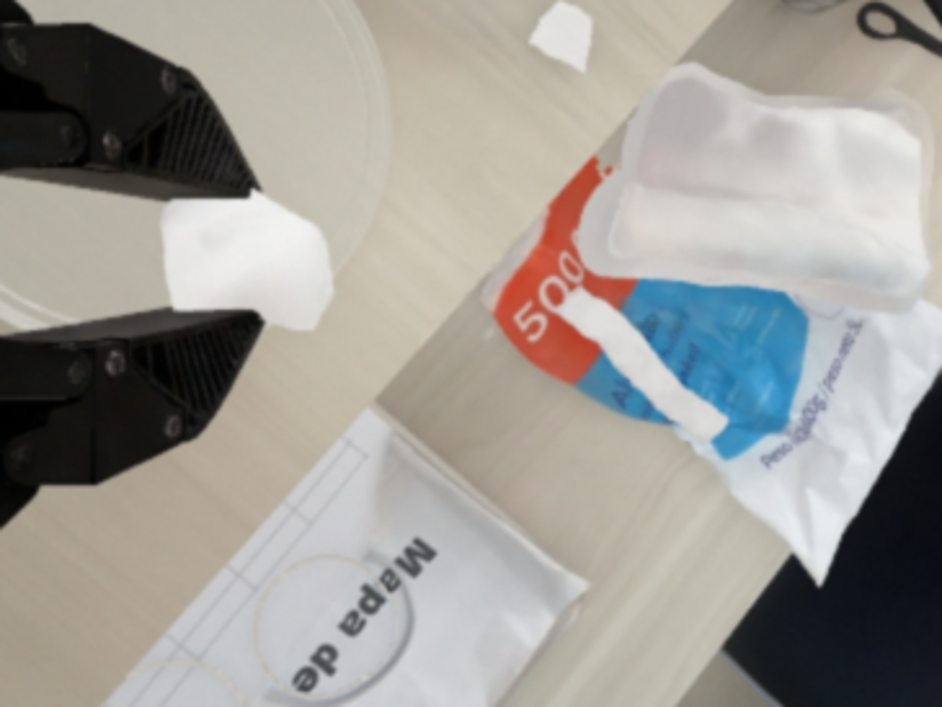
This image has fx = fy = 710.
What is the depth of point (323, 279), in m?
0.186
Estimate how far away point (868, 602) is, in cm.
59.1
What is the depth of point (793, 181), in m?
0.518
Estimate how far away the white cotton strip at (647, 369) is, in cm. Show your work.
Physical span ~ 14.6 cm
Edge pixels: (570, 294), (715, 435)
Span in pixels = sqrt((715 - 570)**2 + (435 - 294)**2) = 202 px
Depth = focal length * physical span / span in pixels = 710 * 14.6 / 202 = 51.3 cm
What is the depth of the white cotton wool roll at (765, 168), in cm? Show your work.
Physical span ~ 14.4 cm
Edge pixels: (750, 286), (775, 95)
Span in pixels = sqrt((775 - 750)**2 + (286 - 95)**2) = 193 px
Depth = focal length * physical span / span in pixels = 710 * 14.4 / 193 = 53.0 cm
